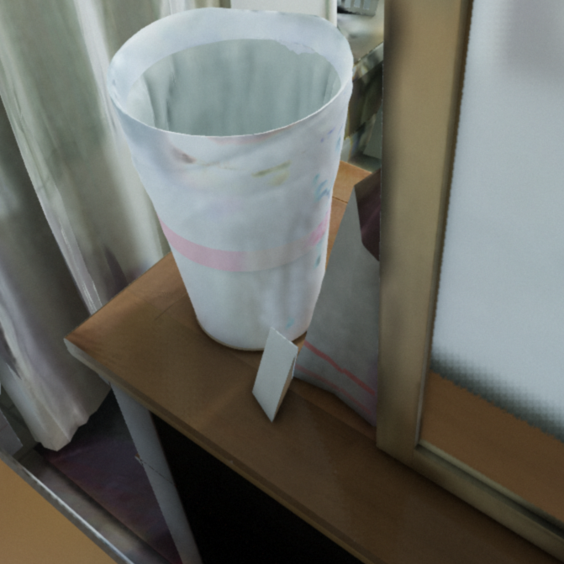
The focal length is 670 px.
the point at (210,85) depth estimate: 29 inches
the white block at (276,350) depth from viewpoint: 27 inches
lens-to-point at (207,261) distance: 27 inches
